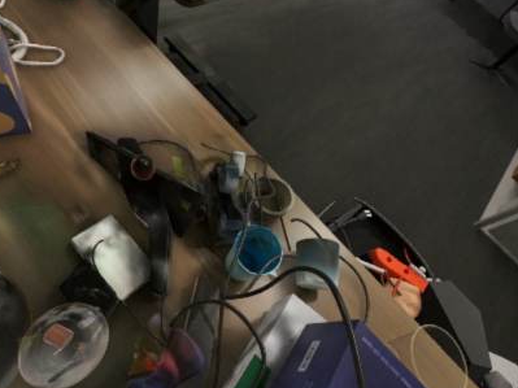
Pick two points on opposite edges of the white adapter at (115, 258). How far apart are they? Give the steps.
Actual size ≈ 12.2 cm
Endpoints: (90, 227), (140, 288)
Size in pixels = √((140 − 90)² + (288 − 227)²) = 79 px
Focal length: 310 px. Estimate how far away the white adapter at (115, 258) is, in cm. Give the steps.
Depth = focal length × actual size ÷ size in pixels = 310 × 12.2 ÷ 79 = 47.9 cm
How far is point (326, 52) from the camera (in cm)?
206.8
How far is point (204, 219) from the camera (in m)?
0.56
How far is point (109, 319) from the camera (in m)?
0.44
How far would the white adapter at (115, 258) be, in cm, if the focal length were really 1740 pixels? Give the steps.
Depth = focal length × actual size ÷ size in pixels = 1740 × 12.2 ÷ 79 = 268.7 cm
